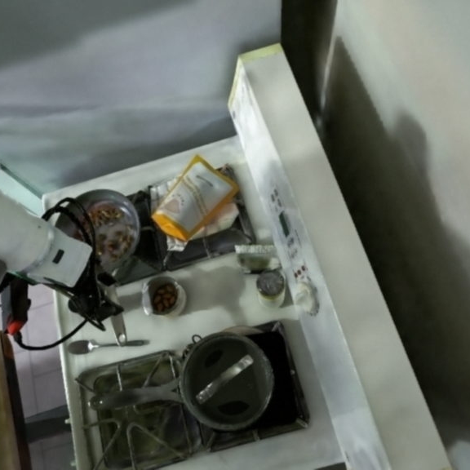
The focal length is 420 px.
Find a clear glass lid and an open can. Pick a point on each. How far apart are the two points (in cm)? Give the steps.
Clear glass lid: at (234, 387), depth ~ 73.3 cm
Open can: at (150, 295), depth ~ 94.1 cm
Gap across the image ~ 22.1 cm
Depth gap = 94.1 - 73.3 = 20.8 cm
Straight-line distance = sqrt(gap across the image**2 + depth gap**2) = sqrt(22.1**2 + 20.8**2) = 30.3 cm
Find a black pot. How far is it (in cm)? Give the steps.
Pixel: (105, 404)
Edge pixels: (89, 407), (170, 391)
Span in the image = sqrt((170 - 89)**2 + (407 - 391)**2) = 83 px
Actual span ~ 14.6 cm
Depth = focal length * actual span / span in the image = 420 * 14.6 / 83 = 73.9 cm
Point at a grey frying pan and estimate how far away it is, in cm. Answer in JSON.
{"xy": [129, 216], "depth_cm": 98.2}
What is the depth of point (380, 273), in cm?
104.4
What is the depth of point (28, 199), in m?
1.14
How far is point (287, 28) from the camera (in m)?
1.18
